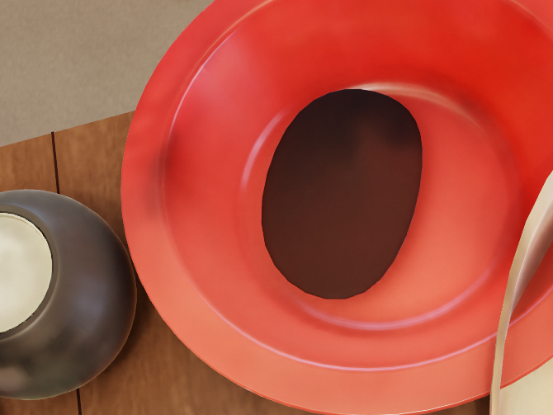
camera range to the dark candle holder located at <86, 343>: 23.0 centimeters
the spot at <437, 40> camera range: 26.6 centimeters
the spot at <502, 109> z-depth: 26.3 centimeters
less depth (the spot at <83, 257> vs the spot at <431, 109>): the spot at <83, 257>
